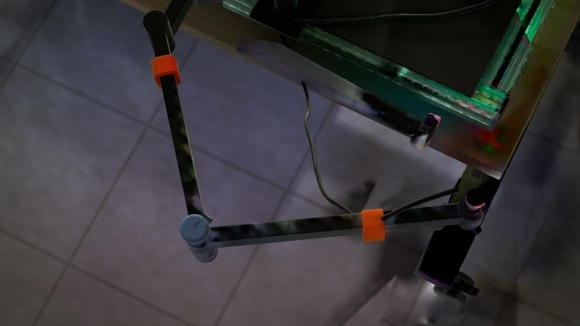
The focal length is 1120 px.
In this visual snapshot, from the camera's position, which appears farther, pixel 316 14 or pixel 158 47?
pixel 316 14

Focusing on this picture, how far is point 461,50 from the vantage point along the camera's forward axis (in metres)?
1.386

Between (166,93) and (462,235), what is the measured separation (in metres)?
1.100

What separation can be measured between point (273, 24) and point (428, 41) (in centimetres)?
19.6

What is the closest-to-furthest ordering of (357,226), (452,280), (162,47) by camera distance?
(357,226) → (162,47) → (452,280)

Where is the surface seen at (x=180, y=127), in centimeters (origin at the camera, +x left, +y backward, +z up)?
(9.5, -97.3, 3.1)

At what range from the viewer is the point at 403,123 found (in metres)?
1.361

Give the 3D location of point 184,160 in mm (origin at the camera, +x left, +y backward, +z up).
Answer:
(91, -963, 2)

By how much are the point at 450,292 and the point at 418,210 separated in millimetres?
1118

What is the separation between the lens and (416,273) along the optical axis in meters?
1.980

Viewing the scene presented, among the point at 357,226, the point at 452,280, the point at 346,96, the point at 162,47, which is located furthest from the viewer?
the point at 452,280

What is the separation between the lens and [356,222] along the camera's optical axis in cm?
91.5

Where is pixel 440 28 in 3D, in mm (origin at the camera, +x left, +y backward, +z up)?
(-188, -1397, 168)

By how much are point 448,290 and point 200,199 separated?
1.100 meters

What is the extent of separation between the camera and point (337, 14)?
1411 mm

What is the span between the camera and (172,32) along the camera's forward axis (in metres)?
1.042

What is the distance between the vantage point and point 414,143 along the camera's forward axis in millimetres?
1365

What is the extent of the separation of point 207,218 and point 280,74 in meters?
0.539

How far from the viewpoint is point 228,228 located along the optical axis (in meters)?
0.917

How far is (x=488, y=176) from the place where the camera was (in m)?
2.017

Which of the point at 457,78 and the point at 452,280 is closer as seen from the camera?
the point at 457,78

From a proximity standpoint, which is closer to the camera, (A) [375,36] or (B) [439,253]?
(A) [375,36]

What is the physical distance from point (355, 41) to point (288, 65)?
0.310 feet
